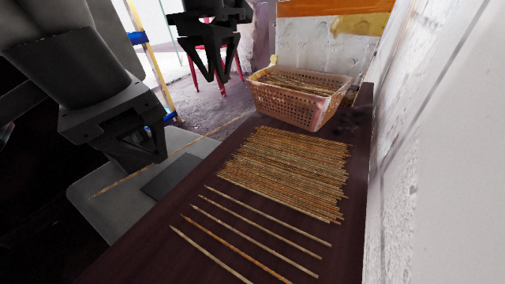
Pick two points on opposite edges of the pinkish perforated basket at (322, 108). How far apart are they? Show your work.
Physical size ≈ 24.8 cm
Edges: (250, 91), (338, 104)
Apparent size = √((338 - 250)² + (104 - 91)²) = 89 px
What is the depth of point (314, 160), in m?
0.342
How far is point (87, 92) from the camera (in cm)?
12.6
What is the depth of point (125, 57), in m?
0.395
